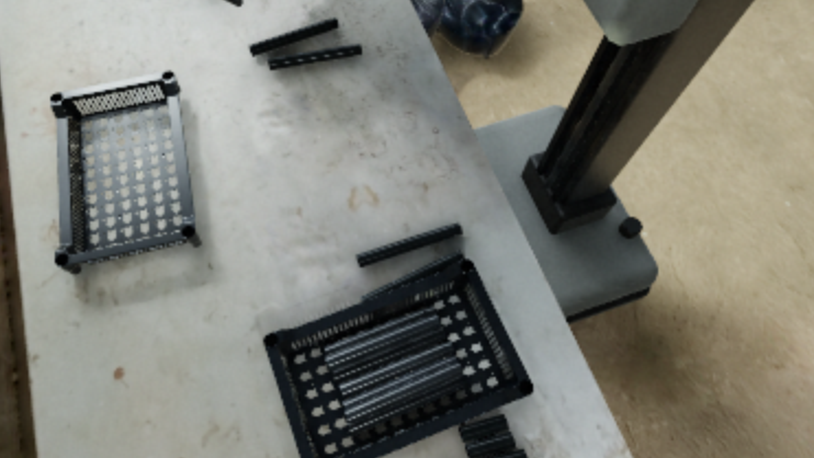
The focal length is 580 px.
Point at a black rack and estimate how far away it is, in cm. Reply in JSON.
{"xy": [66, 115], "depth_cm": 78.6}
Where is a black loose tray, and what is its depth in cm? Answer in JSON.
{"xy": [352, 452], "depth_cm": 62.3}
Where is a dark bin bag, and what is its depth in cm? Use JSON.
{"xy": [492, 16], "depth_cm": 157.0}
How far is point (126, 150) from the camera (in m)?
0.799
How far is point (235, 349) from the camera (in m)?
0.688
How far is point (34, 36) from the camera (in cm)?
88.2
